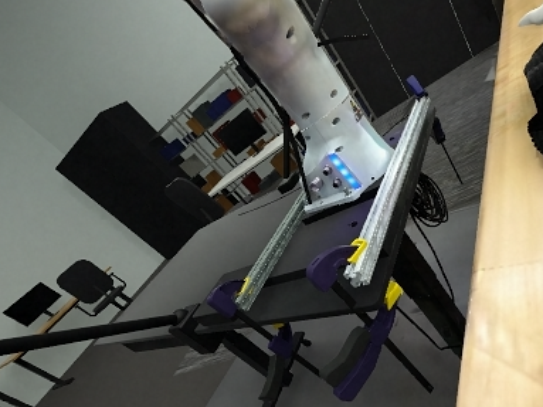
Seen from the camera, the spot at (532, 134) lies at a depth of 0.266 m.
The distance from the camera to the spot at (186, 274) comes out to 1.138 m.
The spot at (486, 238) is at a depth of 0.235 m.
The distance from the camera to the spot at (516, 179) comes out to 0.264 m.
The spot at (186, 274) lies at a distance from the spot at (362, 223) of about 0.785 m.
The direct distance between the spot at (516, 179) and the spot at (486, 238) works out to 0.079 m.
